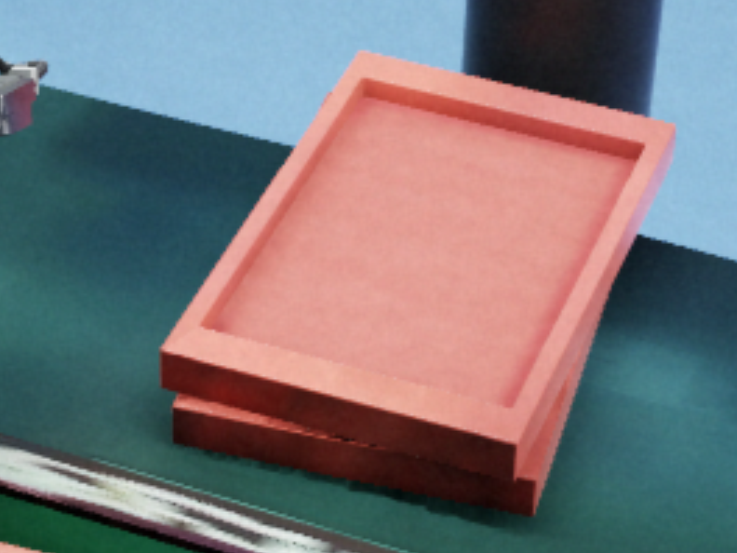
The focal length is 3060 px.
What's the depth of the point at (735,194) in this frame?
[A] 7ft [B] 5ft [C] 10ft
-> C
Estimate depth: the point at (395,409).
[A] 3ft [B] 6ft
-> B
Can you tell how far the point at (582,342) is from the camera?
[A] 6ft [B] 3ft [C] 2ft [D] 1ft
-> A
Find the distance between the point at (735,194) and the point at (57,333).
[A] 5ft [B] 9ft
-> A
